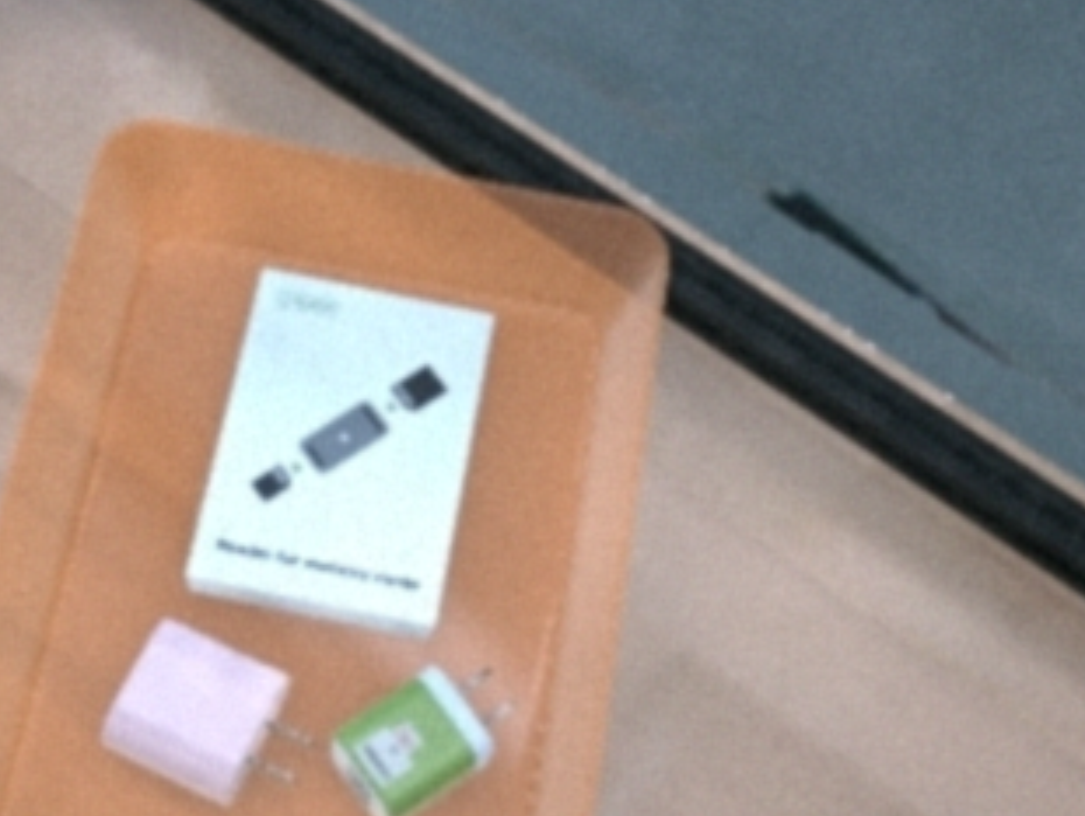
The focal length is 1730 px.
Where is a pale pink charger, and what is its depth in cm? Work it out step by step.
Location: (229, 702)
Opposite edges: (184, 784), (247, 658)
Apparent size = √((247 - 184)² + (784 - 658)²) = 141 px
True size ≈ 4.2 cm
Distance from the camera = focal length · true size / apparent size = 1730 · 4.2 / 141 = 51.5 cm
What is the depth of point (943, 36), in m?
1.660
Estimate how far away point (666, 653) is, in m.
0.576
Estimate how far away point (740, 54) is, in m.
1.634
